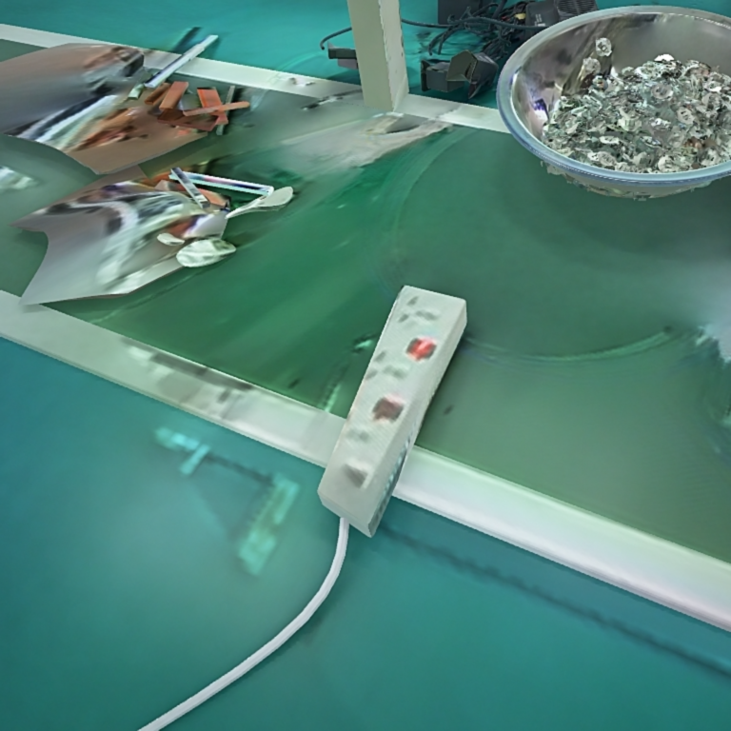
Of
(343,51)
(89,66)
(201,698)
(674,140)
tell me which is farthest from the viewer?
(89,66)

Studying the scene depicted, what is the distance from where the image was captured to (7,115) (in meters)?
0.914

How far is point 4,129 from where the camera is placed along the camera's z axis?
896mm

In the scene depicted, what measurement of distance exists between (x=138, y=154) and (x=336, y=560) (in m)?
0.538

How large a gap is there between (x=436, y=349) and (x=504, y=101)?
271 mm

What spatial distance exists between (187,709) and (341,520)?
16.0 cm

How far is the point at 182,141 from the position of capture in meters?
0.843

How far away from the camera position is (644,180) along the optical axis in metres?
0.616

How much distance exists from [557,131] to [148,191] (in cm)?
43.8

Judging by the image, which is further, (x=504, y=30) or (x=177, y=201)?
(x=504, y=30)

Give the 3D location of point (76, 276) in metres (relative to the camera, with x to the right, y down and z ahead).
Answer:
(-0.285, -0.088, 0.730)

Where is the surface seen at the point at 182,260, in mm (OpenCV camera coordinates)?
(-180, -103, 727)

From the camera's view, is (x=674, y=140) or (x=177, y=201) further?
(x=177, y=201)

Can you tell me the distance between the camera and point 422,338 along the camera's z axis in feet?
1.992

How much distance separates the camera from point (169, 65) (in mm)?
934

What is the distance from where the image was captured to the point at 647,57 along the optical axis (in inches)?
30.59

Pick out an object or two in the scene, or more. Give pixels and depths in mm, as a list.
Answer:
- white power strip (373, 447): 553 mm

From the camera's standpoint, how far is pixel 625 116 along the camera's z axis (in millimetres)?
692
